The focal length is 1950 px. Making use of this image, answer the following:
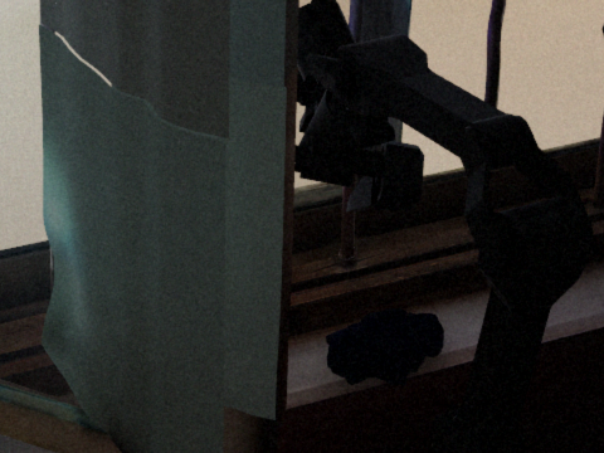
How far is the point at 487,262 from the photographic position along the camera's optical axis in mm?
1504

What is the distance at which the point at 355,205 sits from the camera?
1879mm

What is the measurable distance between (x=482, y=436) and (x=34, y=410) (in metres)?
0.435

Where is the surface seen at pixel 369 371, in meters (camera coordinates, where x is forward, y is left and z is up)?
(1.969, -0.068, -0.147)

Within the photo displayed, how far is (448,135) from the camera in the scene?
155.8 centimetres

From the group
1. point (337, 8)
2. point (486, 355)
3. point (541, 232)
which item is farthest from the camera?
point (337, 8)

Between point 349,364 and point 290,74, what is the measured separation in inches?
20.27

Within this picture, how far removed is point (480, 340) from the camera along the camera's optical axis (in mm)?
1587

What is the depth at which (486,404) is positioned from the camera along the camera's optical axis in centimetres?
160.2

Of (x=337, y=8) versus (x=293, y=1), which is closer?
(x=293, y=1)

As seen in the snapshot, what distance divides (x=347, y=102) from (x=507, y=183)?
596 mm

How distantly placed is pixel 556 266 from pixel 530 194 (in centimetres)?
76.8

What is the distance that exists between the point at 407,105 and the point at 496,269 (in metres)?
0.186

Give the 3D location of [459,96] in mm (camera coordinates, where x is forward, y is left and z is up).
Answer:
(1579, -128, 106)

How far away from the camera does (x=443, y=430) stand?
5.434ft

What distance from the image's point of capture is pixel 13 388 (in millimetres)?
1832

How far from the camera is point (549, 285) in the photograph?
151.6cm

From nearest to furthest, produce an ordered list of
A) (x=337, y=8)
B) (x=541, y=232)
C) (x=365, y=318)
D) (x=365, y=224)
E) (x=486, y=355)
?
1. (x=541, y=232)
2. (x=486, y=355)
3. (x=337, y=8)
4. (x=365, y=318)
5. (x=365, y=224)

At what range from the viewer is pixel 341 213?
2.150 meters

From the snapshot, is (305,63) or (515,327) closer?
(515,327)

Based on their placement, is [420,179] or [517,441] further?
[420,179]

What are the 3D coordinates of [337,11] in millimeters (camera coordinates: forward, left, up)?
(1737, -32, 191)

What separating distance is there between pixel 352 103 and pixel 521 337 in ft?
0.852
